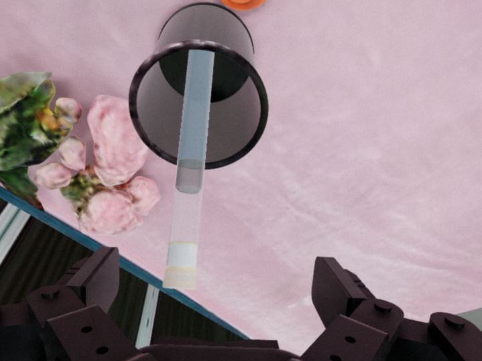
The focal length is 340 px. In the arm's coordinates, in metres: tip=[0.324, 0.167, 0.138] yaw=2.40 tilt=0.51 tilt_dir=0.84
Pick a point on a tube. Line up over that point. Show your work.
Tube: at (195, 155)
Where the gripper would land: (222, 80)
Gap right in the image ≈ -0.017 m
Gap up in the image ≈ -0.006 m
Image right, in the arm's axes = (cos(yaw), sin(yaw)) = (cos(2.40), sin(2.40)) = (-0.737, 0.675)
Image up, in the arm's axes = (-sin(yaw), cos(yaw)) = (-0.675, -0.737)
Move = gap right × image right + gap up × image up = -0.017 × (-0.737, 0.675) + (-0.006) × (-0.675, -0.737) = (0.017, -0.007) m
Target = tip + move = (0.324, 0.167) + (0.017, -0.007) = (0.341, 0.160) m
Distance to move = √(0.017² + (-0.007)²) = 0.018 m
Lined up already (within 0.02 m)? 0.018 < 0.02, so yes
